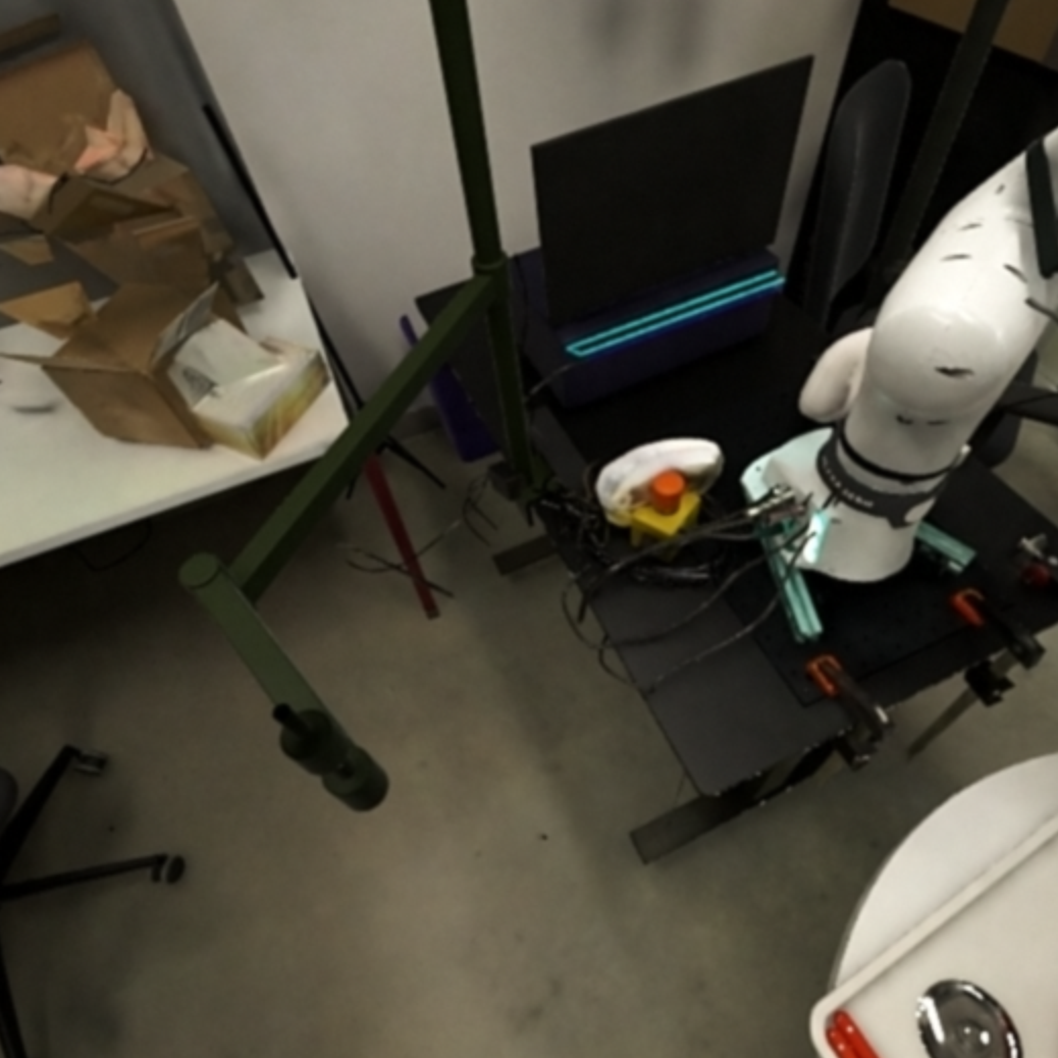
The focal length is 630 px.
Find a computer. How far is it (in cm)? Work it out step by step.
Location: (651, 186)
Edges: (639, 110), (705, 313)
Apparent size = √((705 − 639)² + (313 − 110)²) = 213 px
True size ≈ 30.9 cm
Distance from the camera = focal length × true size / apparent size = 630 × 30.9 / 213 = 91.4 cm
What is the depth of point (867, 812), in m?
1.416
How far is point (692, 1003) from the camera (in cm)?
125.2
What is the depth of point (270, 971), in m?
1.350
